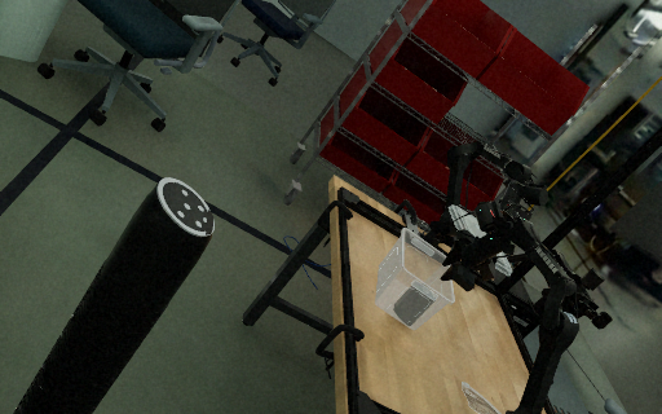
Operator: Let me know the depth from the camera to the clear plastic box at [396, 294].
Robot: 5.0ft
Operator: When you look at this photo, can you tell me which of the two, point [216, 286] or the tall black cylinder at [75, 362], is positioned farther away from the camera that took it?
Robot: point [216, 286]
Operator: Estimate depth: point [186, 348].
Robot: 6.8ft
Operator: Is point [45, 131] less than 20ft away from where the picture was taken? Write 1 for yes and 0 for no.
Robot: 1
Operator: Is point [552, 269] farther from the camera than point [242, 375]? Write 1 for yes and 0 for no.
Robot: 0
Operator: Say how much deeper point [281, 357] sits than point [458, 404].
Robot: 2.9ft
